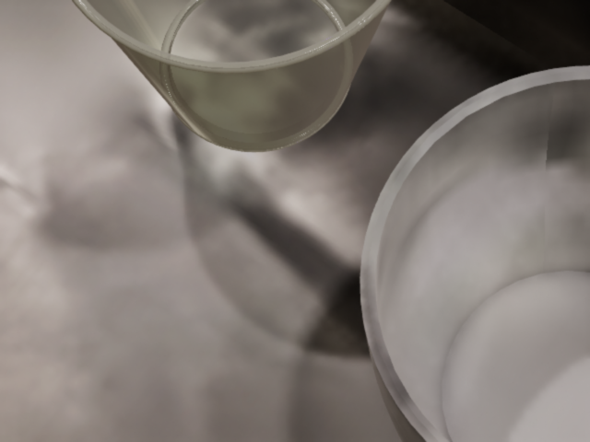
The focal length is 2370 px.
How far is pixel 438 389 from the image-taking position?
0.614 metres

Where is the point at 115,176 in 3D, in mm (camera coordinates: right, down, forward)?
(-49, -12, 645)

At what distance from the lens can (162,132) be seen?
25.57 inches

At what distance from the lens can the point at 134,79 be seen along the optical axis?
0.655 metres

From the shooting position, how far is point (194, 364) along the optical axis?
2.050ft

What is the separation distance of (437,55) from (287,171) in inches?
2.11

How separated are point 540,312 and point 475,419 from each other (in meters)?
0.034

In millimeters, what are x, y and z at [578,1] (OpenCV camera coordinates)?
(74, -57, 618)

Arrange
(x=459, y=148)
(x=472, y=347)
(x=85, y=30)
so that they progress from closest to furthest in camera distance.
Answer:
1. (x=459, y=148)
2. (x=472, y=347)
3. (x=85, y=30)

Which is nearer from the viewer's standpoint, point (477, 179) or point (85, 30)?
point (477, 179)

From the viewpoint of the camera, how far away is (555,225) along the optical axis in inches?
24.22

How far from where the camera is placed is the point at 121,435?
2.029ft

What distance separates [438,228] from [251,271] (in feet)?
0.208

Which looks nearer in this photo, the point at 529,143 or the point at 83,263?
the point at 529,143

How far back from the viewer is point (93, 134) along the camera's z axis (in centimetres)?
65.0

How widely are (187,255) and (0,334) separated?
2.13 inches

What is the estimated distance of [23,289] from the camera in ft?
2.081

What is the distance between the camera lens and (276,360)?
624 millimetres

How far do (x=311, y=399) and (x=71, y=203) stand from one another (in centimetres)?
8.6

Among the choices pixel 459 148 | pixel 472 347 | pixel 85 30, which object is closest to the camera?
pixel 459 148

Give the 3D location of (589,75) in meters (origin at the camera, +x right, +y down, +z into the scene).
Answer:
(0.069, -0.034, 0.552)

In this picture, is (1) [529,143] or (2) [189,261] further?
(2) [189,261]

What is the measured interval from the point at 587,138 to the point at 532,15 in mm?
70
